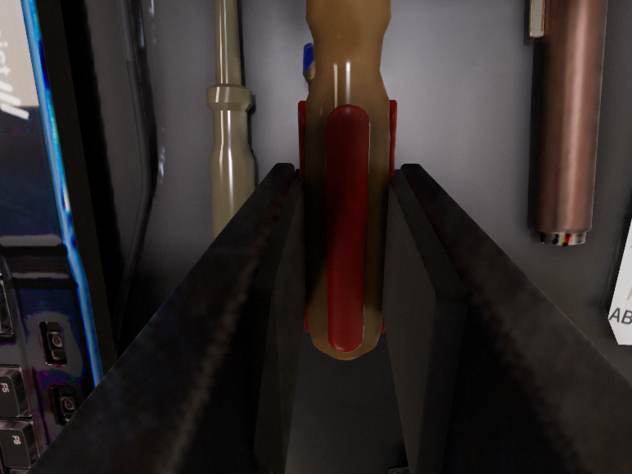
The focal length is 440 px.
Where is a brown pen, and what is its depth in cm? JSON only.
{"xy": [575, 58], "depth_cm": 11.7}
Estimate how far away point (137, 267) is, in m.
0.153
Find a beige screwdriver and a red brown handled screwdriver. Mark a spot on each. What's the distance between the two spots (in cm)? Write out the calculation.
Beige screwdriver: at (241, 172), depth: about 13.1 cm
Red brown handled screwdriver: at (347, 137), depth: about 7.3 cm
Offset across the image: about 2.9 cm
Depth offset = 13.1 - 7.3 = 5.8 cm
Straight-line distance = sqrt(offset across the image^2 + depth offset^2) = sqrt(2.9^2 + 5.8^2) = 6.5 cm
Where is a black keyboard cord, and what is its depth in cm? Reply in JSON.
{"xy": [125, 24], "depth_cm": 12.4}
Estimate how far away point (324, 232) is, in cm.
8.3
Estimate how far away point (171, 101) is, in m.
0.139
